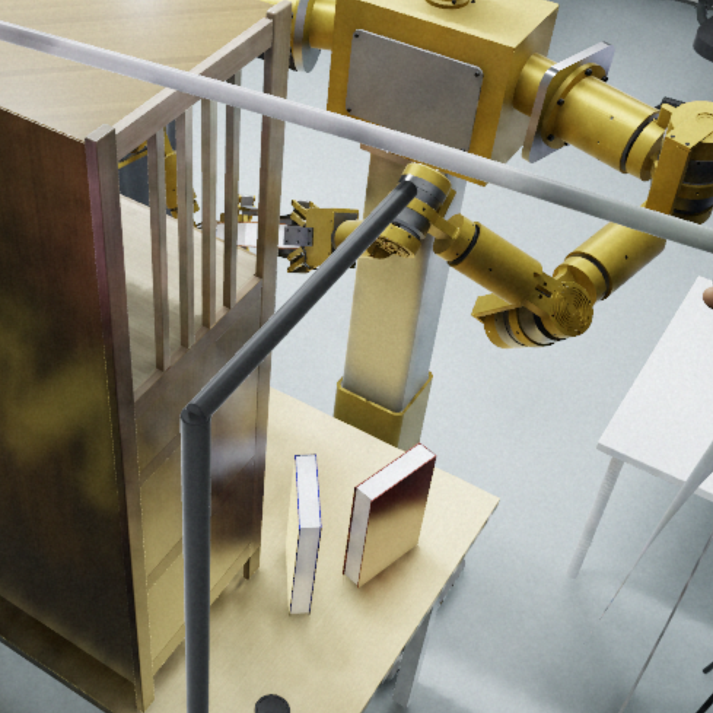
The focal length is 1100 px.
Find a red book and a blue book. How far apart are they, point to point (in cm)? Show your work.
Red book: at (397, 506), depth: about 189.5 cm
Blue book: at (301, 599), depth: about 192.1 cm
Offset across the image: about 23.3 cm
Depth offset = 192.1 - 189.5 = 2.6 cm
Total distance = sqrt(offset across the image^2 + depth offset^2) = sqrt(23.3^2 + 2.6^2) = 23.4 cm
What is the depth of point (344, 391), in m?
2.323
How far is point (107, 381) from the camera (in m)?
1.280
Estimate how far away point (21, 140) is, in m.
1.116
